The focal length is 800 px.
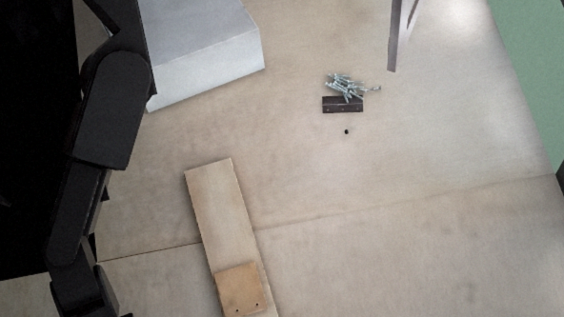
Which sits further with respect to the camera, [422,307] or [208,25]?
[208,25]

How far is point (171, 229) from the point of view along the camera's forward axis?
4.400ft

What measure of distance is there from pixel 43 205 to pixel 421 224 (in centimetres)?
99.9

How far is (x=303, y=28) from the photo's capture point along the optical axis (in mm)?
1492

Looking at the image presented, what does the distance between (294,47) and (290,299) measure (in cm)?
47.3

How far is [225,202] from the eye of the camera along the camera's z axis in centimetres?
133.9

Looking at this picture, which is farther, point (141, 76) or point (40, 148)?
point (40, 148)

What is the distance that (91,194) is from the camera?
1.135 m

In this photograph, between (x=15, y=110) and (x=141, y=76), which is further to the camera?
(x=15, y=110)

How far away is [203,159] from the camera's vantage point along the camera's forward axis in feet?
4.567

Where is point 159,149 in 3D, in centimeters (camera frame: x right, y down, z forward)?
(-21.4, -1.5, 140.7)

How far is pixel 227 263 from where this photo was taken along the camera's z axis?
50.93 inches

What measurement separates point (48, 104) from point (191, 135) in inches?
30.01

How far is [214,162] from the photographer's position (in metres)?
1.372

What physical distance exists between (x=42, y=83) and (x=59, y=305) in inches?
40.90

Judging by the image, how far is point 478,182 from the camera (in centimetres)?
133.4

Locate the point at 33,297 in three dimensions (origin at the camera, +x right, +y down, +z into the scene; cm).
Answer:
(-40.4, 22.7, 130.9)
